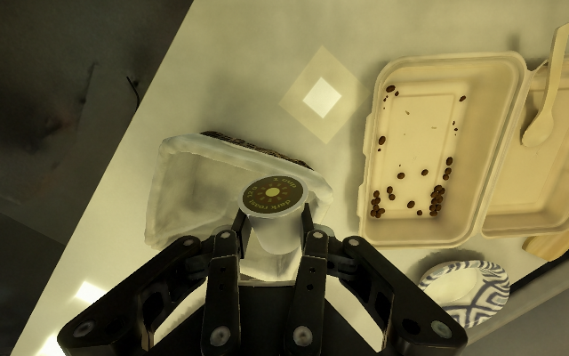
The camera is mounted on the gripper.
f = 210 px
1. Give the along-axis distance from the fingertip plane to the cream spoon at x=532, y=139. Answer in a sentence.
The forward distance from the fingertips along the tool axis to the cream spoon is 5.3 inches.
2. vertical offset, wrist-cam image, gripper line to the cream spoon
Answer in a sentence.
Looking through the wrist camera, the vertical separation between the gripper's forward line and the cream spoon is 1.2 inches up.
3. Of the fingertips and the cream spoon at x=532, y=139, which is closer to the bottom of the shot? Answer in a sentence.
The fingertips are closer to the bottom edge than the cream spoon at x=532, y=139.
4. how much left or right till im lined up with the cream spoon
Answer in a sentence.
For the fingers to line up with the cream spoon, the hand should shift 13.1 inches to the right.
